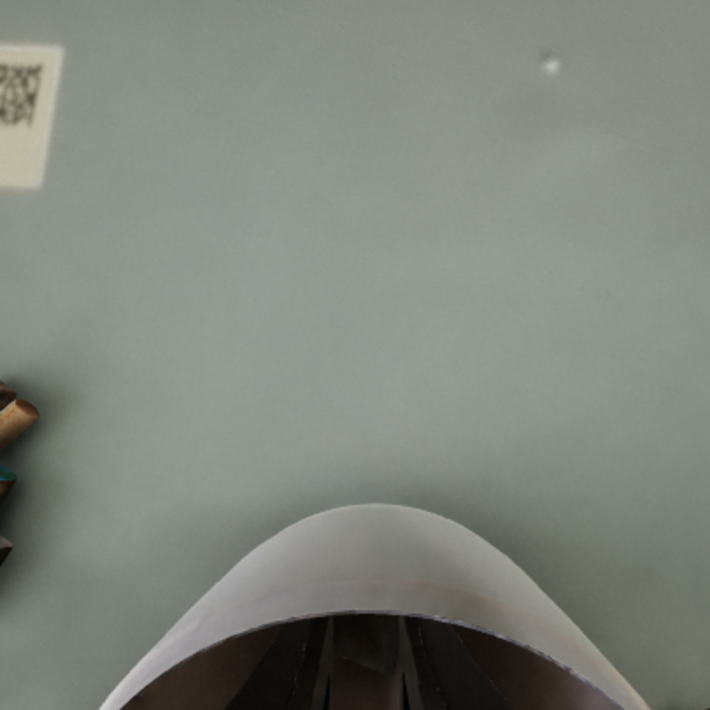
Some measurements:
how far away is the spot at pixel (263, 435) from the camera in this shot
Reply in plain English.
122 mm from the camera.
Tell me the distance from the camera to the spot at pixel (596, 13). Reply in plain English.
The camera is 146 mm from the spot at pixel (596, 13).
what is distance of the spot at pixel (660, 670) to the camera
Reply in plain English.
Depth: 104 mm.
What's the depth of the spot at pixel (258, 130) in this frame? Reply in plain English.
It's 143 mm away.
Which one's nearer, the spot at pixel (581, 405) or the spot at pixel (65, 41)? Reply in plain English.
The spot at pixel (581, 405), by the look of it.
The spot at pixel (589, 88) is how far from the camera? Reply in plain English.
About 140 mm from the camera.
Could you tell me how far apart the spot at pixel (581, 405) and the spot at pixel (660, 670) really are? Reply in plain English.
Just about 64 mm.
